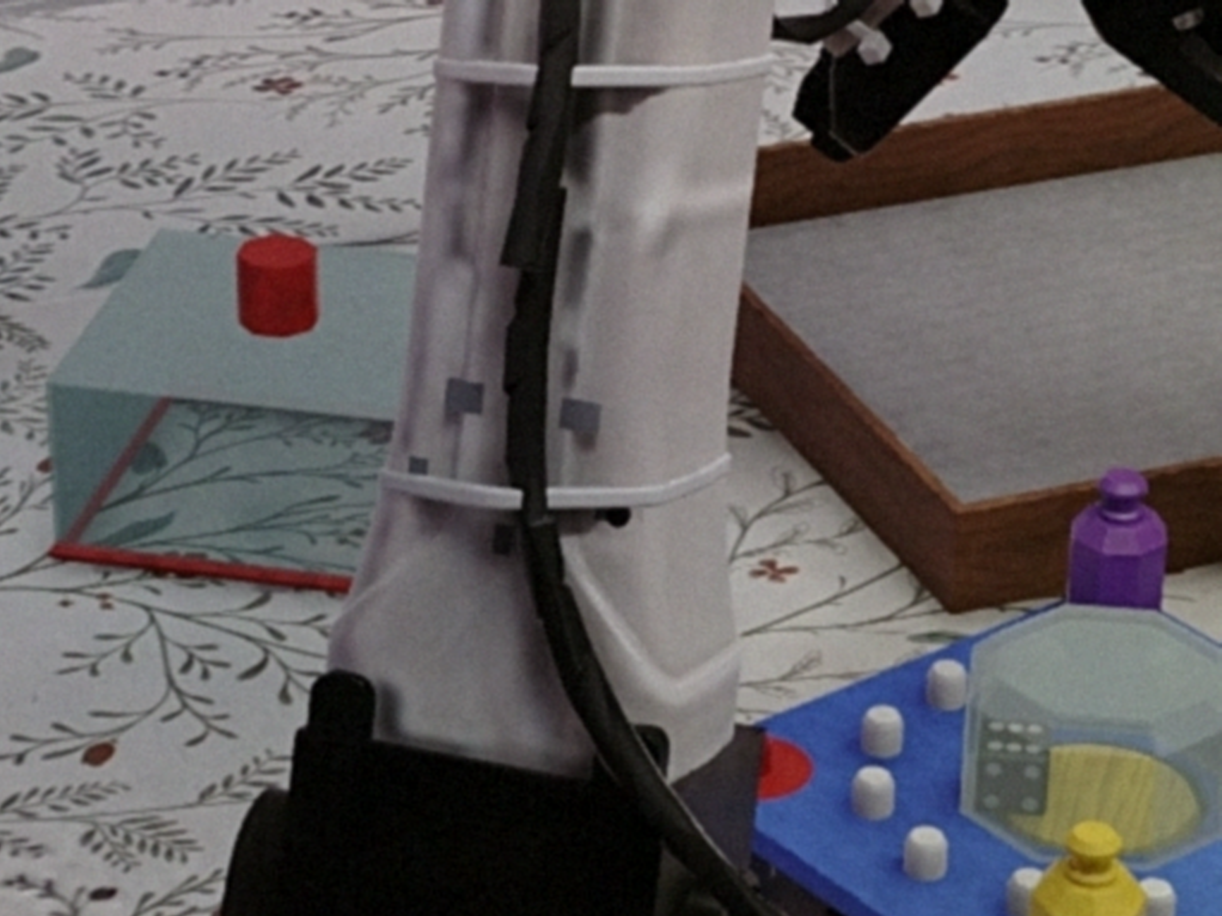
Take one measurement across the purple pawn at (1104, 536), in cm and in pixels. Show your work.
True size ≈ 2.2 cm
Opposite edges: (1071, 534), (1166, 542)
Size in pixels = sqrt((1166 - 1071)^2 + (542 - 534)^2) = 95 px
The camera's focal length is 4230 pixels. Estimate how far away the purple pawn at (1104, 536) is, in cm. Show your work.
Depth = focal length * true size / size in pixels = 4230 * 2.2 / 95 = 98.0 cm
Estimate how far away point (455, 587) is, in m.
0.702
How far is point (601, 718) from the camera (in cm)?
68.3
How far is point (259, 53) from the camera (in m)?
1.409
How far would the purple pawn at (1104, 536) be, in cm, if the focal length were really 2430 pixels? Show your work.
Depth = focal length * true size / size in pixels = 2430 * 2.2 / 95 = 56.3 cm
